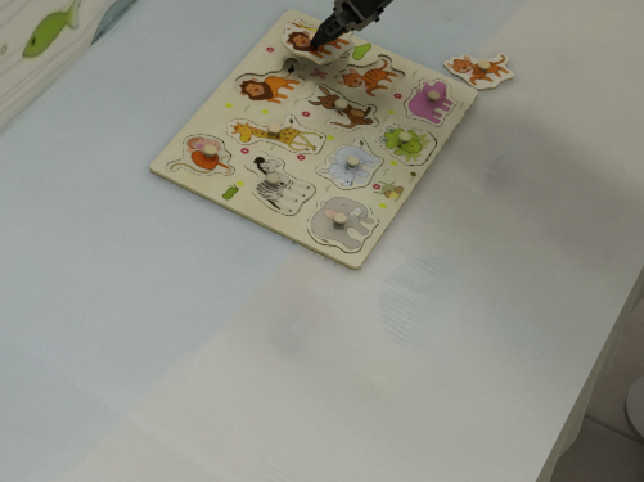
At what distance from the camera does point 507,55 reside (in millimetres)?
1623

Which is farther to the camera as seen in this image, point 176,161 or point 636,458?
point 636,458

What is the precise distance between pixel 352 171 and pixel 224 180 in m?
0.12

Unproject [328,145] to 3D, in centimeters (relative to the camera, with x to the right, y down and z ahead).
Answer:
(0.6, -9.0, 148.4)

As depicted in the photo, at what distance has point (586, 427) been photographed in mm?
2266

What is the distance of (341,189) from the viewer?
4.743ft

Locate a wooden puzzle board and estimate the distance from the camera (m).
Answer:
[283,76], 1.548 m

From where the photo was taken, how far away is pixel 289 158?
4.801 feet

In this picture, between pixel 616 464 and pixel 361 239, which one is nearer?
pixel 361 239

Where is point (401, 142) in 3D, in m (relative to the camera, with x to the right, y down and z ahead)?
(0.076, -0.095, 1.502)

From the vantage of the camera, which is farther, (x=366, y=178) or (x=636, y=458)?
(x=636, y=458)

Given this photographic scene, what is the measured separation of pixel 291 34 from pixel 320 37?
4.0 cm

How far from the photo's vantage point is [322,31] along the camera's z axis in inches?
59.38

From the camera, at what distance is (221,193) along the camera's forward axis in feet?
4.65

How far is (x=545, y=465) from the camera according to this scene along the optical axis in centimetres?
127.9

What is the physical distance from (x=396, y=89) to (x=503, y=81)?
0.12 metres

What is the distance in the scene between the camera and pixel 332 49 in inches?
60.46

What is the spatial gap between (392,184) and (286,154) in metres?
0.10
